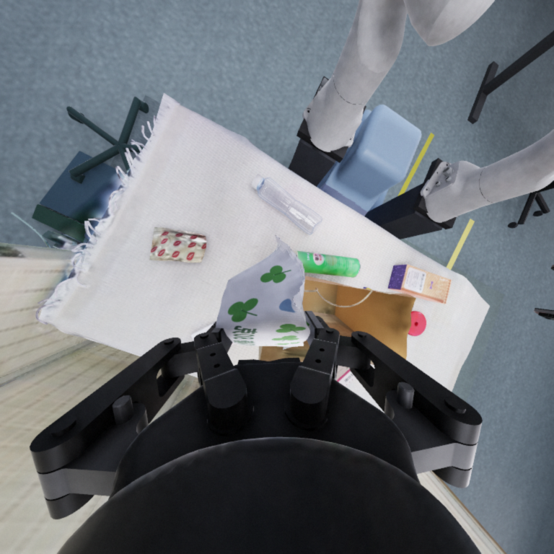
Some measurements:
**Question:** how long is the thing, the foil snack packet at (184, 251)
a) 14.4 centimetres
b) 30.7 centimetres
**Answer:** a

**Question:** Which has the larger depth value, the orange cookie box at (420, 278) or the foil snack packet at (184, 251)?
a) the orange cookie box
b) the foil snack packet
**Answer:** a

